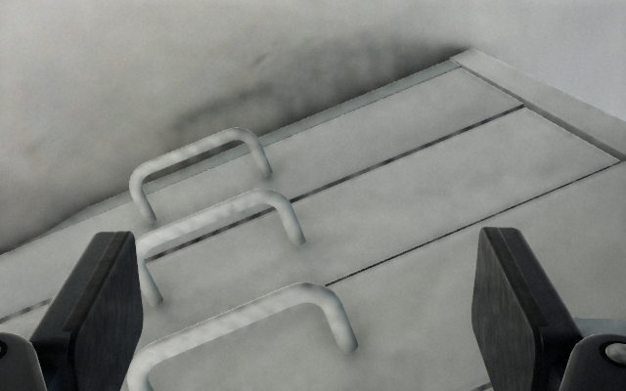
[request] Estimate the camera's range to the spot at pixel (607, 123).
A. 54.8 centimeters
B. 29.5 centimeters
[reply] B
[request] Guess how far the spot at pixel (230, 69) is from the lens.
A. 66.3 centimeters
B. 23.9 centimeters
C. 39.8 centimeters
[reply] C
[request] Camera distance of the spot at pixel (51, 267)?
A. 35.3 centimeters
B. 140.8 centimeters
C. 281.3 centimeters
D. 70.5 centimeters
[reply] A
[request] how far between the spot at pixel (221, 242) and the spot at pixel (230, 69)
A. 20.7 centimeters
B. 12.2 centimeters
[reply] B
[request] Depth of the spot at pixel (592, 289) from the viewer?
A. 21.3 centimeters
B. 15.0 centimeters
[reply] A
